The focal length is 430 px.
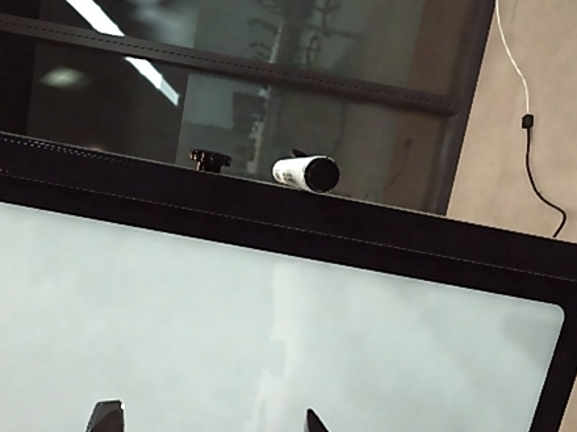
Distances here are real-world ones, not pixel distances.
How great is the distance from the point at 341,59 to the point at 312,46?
13.6 cm

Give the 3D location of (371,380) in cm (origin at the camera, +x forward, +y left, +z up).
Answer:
(25.6, -4.8, -9.8)

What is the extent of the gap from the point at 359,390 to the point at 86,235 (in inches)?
7.21

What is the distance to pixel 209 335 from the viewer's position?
0.24 meters

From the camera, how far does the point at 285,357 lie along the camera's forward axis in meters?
0.25

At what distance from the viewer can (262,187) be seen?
0.723 feet

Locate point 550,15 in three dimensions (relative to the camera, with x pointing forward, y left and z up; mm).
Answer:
(1488, -832, 645)

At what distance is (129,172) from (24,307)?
0.10 m

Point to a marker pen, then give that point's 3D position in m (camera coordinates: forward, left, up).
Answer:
(299, 173), at (0.192, -0.003, 0.018)

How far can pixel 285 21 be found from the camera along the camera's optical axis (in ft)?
6.06

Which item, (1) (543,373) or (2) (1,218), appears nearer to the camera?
(2) (1,218)

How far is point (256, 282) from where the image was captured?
0.793 ft

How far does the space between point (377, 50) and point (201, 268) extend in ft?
6.10

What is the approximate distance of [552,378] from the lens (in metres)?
0.27

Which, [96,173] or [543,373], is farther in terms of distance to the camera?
[543,373]

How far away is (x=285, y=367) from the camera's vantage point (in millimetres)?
249

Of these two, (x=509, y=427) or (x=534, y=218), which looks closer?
(x=509, y=427)

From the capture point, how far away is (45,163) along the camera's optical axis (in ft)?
0.68
